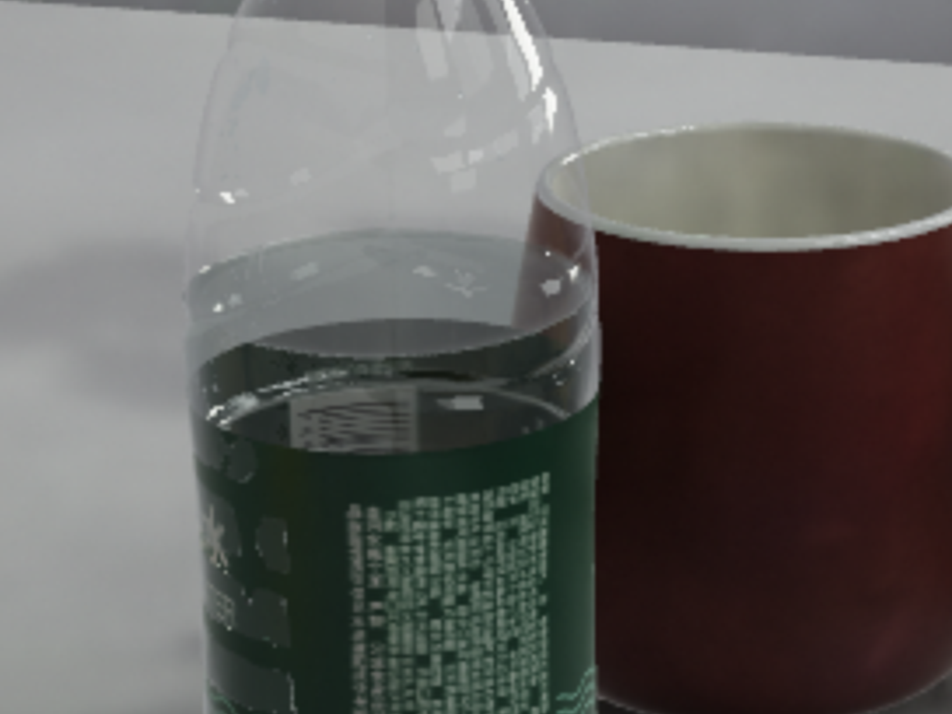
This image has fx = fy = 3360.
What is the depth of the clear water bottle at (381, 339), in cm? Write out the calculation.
Actual size ≈ 5.9 cm
Edges: (182, 339), (598, 339)
Size in pixels = 598 − 182 = 416 px
Distance from the camera = focal length × actual size ÷ size in pixels = 3360 × 5.9 ÷ 416 = 47.7 cm
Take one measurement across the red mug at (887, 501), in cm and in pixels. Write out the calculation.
Actual size ≈ 10.7 cm
Edges: (878, 133), (893, 706)
Size in pixels = √((893 − 878)² + (706 − 133)²) = 573 px
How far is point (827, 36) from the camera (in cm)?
107.0
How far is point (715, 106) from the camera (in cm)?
98.7
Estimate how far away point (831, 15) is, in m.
1.068
